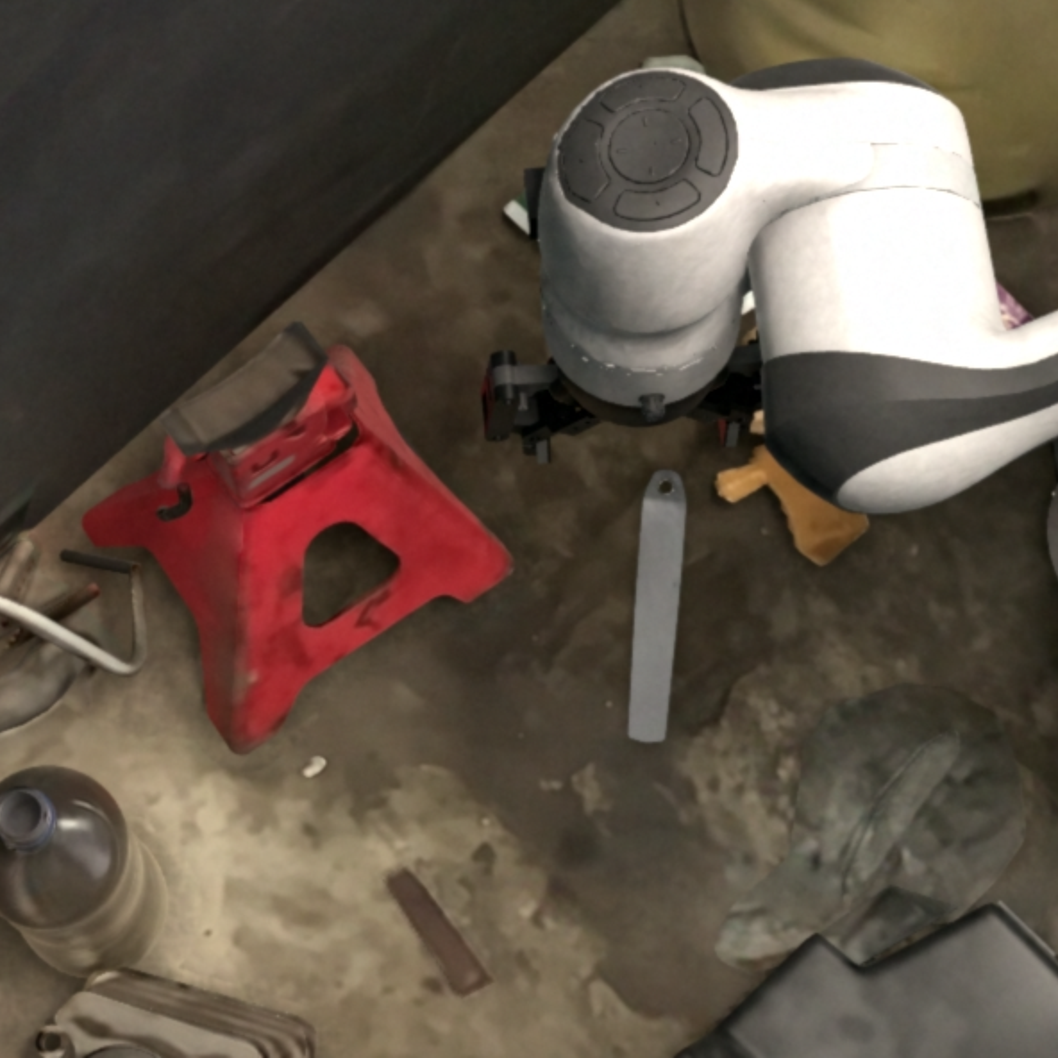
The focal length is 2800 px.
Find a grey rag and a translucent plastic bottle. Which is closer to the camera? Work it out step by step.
Grey rag: pixel (940, 810), depth ≈ 160.4 cm
Translucent plastic bottle: pixel (54, 869), depth ≈ 141.1 cm
Compare the depths: 141.1 < 160.4
Closer: translucent plastic bottle
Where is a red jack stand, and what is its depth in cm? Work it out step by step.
Pixel: (202, 510)
Endpoints: (182, 598), (409, 443)
Size in pixels = √((409 - 182)² + (598 - 443)²) = 275 px
Physical size ≈ 16.0 cm
Depth = focal length · physical size / size in pixels = 2800 · 16.0 / 275 = 162.9 cm
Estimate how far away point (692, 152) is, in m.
1.083
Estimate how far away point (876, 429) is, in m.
1.077
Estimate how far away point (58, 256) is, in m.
1.471
